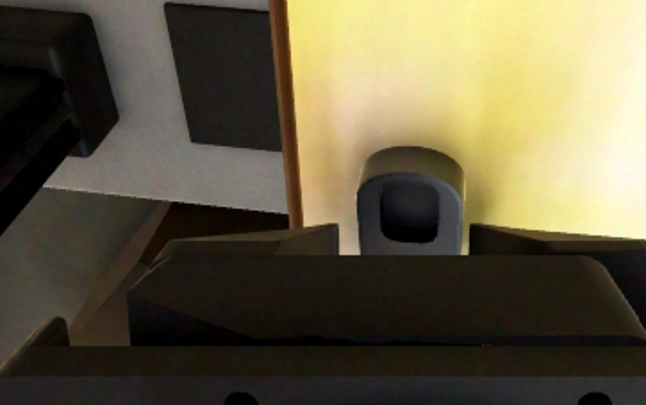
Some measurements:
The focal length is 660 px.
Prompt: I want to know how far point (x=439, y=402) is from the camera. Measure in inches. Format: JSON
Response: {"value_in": 3.0}

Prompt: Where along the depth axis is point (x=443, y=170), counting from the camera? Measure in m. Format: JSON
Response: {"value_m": 0.160}

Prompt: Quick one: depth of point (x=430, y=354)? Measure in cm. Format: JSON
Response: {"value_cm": 7.9}

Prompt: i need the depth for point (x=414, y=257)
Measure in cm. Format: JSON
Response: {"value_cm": 9.9}

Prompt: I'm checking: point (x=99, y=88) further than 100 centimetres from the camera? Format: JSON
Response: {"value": false}

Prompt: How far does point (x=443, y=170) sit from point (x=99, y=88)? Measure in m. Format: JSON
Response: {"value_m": 0.739}

